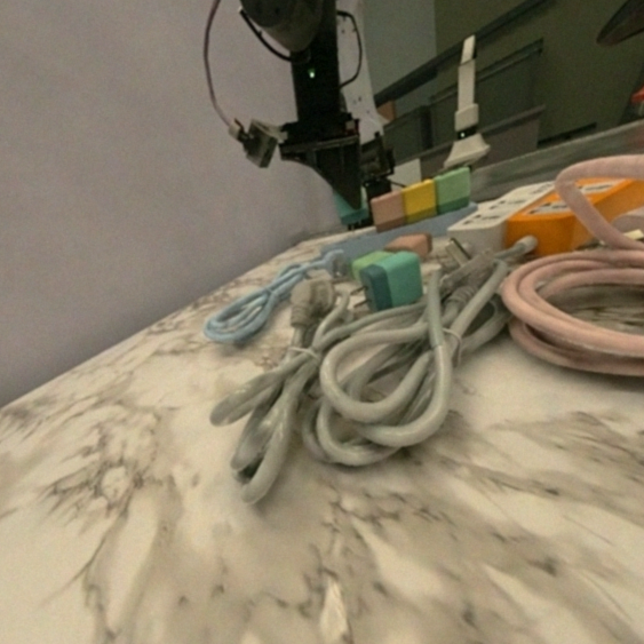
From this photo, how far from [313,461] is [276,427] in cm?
3.7

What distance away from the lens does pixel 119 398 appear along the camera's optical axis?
23.2 centimetres

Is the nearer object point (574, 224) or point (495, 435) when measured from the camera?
point (495, 435)

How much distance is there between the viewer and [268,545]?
0.09 m

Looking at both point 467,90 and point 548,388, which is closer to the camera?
point 548,388

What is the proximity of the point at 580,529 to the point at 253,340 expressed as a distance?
240mm

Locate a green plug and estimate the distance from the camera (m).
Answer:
[455, 187], 0.313 m

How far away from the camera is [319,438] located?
0.327 ft

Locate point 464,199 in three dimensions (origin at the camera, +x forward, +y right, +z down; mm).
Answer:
(318, 191, -158)

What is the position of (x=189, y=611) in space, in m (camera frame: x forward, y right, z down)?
(0.076, -0.047, 0.103)

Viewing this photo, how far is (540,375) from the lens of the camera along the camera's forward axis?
11.1 centimetres

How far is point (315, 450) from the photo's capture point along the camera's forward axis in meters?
0.11

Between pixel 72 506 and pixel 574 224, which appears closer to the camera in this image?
pixel 72 506

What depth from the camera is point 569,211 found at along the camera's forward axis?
19.2 centimetres

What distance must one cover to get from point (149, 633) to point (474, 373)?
17.1 cm

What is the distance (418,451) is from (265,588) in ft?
0.25

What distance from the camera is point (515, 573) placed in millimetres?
62

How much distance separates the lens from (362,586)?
6.9cm

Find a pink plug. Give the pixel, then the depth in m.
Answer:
(383, 206), 0.338 m

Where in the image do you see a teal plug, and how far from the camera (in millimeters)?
[347,217], 354 millimeters
